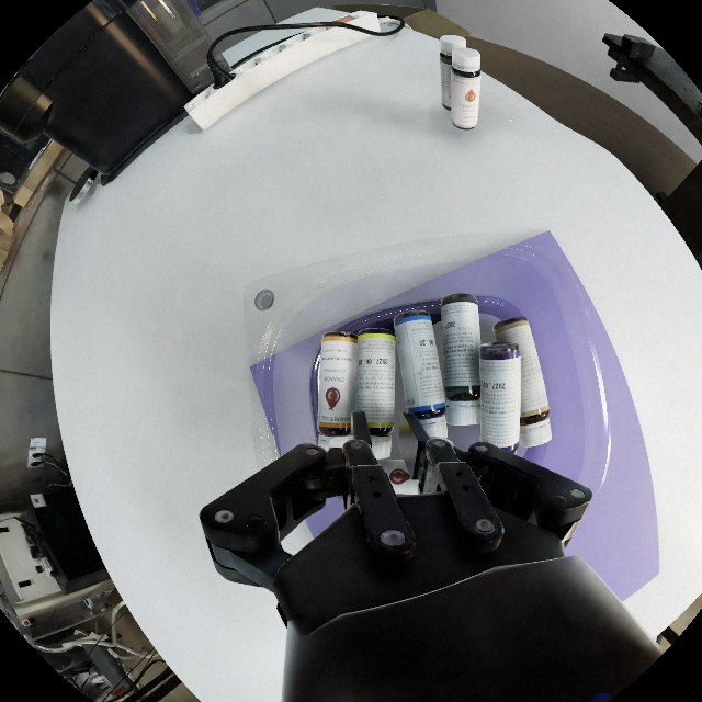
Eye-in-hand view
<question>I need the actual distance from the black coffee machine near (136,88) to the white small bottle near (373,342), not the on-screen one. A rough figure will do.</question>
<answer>54 centimeters</answer>
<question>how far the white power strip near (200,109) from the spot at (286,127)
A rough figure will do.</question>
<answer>15 centimeters</answer>
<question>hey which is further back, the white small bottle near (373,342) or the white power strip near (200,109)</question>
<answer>the white power strip</answer>
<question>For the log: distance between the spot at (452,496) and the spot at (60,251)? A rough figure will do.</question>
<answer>75 centimeters</answer>
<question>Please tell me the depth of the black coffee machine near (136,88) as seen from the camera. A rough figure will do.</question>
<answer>25 centimeters</answer>
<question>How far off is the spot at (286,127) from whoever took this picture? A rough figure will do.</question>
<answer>27 centimeters</answer>
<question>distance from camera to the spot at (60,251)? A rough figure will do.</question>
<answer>39 centimeters</answer>
